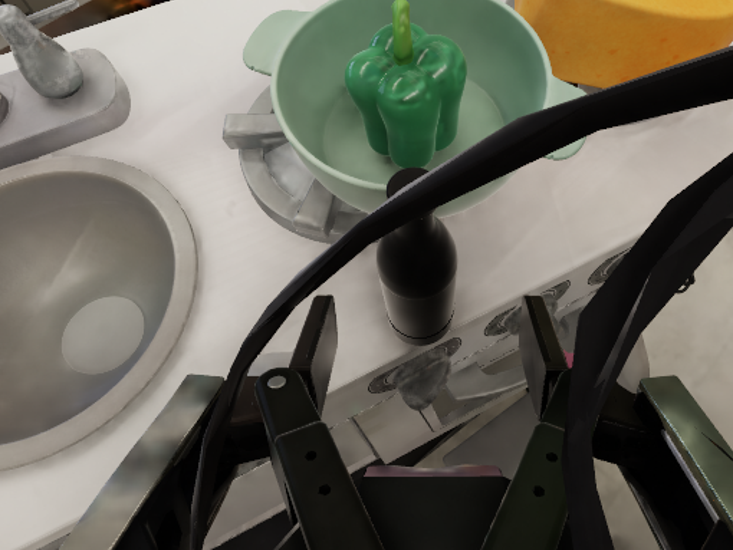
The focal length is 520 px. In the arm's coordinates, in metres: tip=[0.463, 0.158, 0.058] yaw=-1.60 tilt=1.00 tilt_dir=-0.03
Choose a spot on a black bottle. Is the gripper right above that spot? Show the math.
Black bottle: at (430, 289)
Going straight down, the gripper lands at: (427, 383)
Gap right in the picture ~ 0.000 m
Gap up in the picture ~ 0.009 m
Picture right, in the arm's axes = (cos(yaw), sin(yaw)) = (cos(-1.60), sin(-1.60)) = (-0.029, -1.000)
Picture up, in the arm's axes = (-sin(yaw), cos(yaw)) = (1.000, -0.029)
Move = gap right * picture right + gap up * picture up = 0.000 * (-0.029, -1.000) + 0.009 * (1.000, -0.029) = (0.009, 0.000) m
Goal = tip + move = (0.463, 0.158) + (0.009, 0.000) = (0.472, 0.158) m
Length of the move = sqrt(0.009**2 + 0.000**2) = 0.009 m
Lined up (within 0.02 m)? 0.009 < 0.02, so yes
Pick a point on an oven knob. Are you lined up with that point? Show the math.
Oven knob: at (418, 387)
Going straight down, the gripper lands at: (427, 383)
Gap right in the picture ~ -0.005 m
Gap up in the picture ~ -0.002 m
Picture right, in the arm's axes = (cos(yaw), sin(yaw)) = (cos(-1.60), sin(-1.60)) = (-0.029, -1.000)
Picture up, in the arm's axes = (-sin(yaw), cos(yaw)) = (1.000, -0.029)
Move = gap right * picture right + gap up * picture up = -0.005 * (-0.029, -1.000) + (-0.002) * (1.000, -0.029) = (-0.002, 0.005) m
Goal = tip + move = (0.463, 0.158) + (-0.002, 0.005) = (0.461, 0.163) m
Length of the move = sqrt((-0.002)**2 + 0.005**2) = 0.005 m
Lined up (within 0.02 m)? 0.005 < 0.02, so yes
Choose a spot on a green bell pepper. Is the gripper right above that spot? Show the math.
Green bell pepper: at (381, 84)
Going straight down, the gripper lands at: (427, 383)
Gap right in the picture ~ -0.020 m
Gap up in the picture ~ 0.088 m
Picture right, in the arm's axes = (cos(yaw), sin(yaw)) = (cos(-1.60), sin(-1.60)) = (-0.029, -1.000)
Picture up, in the arm's axes = (-sin(yaw), cos(yaw)) = (1.000, -0.029)
Move = gap right * picture right + gap up * picture up = -0.020 * (-0.029, -1.000) + 0.088 * (1.000, -0.029) = (0.089, 0.017) m
Goal = tip + move = (0.463, 0.158) + (0.089, 0.017) = (0.552, 0.175) m
Length of the move = sqrt(0.089**2 + 0.017**2) = 0.091 m
Lined up (within 0.02 m)? 0.091 >= 0.02, so no
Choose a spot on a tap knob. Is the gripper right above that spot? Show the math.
Tap knob: at (51, 76)
Going straight down, the gripper lands at: (427, 383)
Gap right in the picture ~ -0.206 m
Gap up in the picture ~ 0.149 m
Picture right, in the arm's axes = (cos(yaw), sin(yaw)) = (cos(-1.60), sin(-1.60)) = (-0.029, -1.000)
Picture up, in the arm's axes = (-sin(yaw), cos(yaw)) = (1.000, -0.029)
Move = gap right * picture right + gap up * picture up = -0.206 * (-0.029, -1.000) + 0.149 * (1.000, -0.029) = (0.155, 0.202) m
Goal = tip + move = (0.463, 0.158) + (0.155, 0.202) = (0.618, 0.360) m
Length of the move = sqrt(0.155**2 + 0.202**2) = 0.255 m
Lined up (within 0.02 m)? 0.255 >= 0.02, so no
